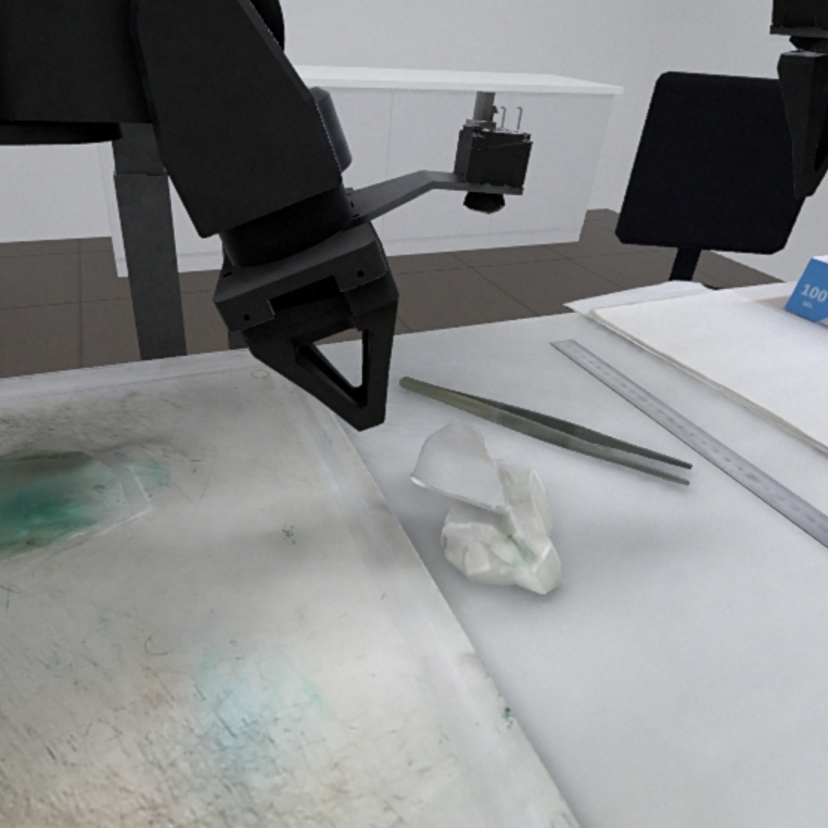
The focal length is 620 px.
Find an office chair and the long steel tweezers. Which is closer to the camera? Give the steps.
Office chair: at (703, 188), depth: about 145.9 cm
Long steel tweezers: at (572, 440), depth: about 40.7 cm
Depths: 40.7 < 145.9
Closer: long steel tweezers
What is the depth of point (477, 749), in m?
0.23
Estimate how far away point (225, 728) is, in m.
0.23
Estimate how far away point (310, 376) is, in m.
0.28
